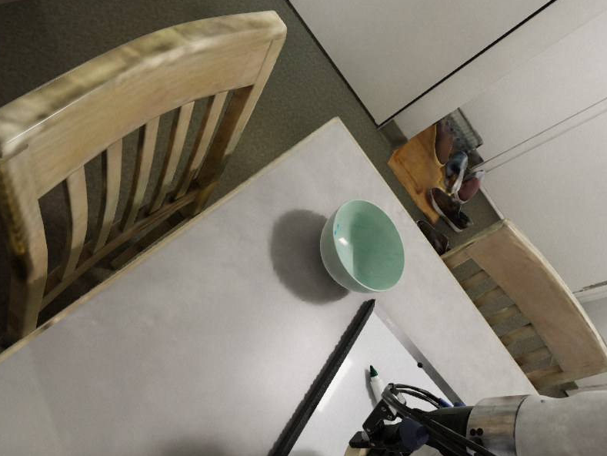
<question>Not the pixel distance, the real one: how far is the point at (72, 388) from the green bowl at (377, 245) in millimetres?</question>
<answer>Best guess: 482 millimetres.</answer>
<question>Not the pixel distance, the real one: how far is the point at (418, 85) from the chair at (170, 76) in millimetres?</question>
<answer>Best guess: 1695 millimetres.</answer>
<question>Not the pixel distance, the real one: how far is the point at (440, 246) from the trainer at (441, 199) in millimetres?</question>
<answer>Best guess: 286 millimetres.</answer>
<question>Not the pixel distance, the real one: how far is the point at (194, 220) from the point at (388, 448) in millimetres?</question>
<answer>Best guess: 369 millimetres.</answer>
